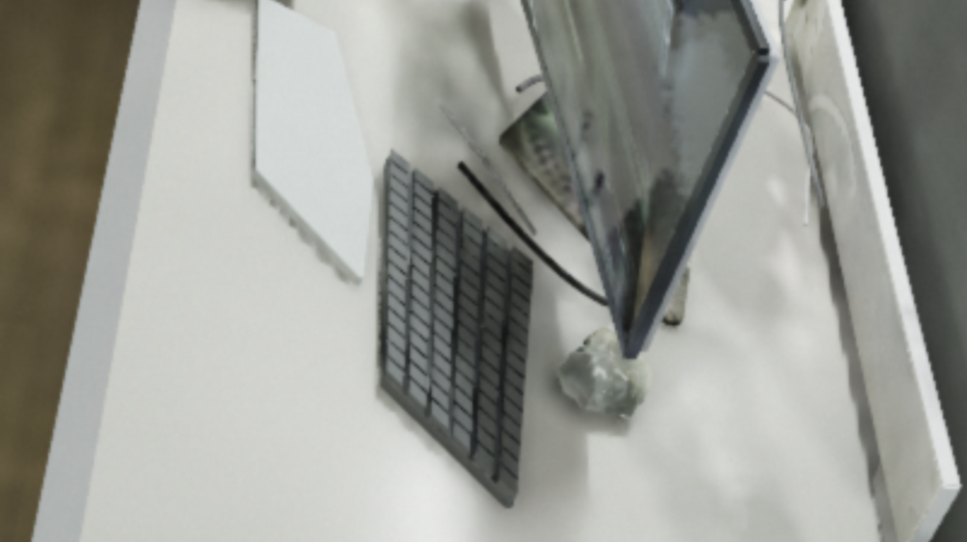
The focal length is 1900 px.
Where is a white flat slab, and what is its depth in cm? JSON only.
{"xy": [305, 169], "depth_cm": 181.6}
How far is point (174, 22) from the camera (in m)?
1.947
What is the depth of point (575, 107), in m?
1.785
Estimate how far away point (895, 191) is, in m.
1.908
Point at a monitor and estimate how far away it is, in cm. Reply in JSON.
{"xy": [616, 138], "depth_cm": 167.2}
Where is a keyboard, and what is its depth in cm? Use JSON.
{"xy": [459, 311], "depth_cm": 171.6}
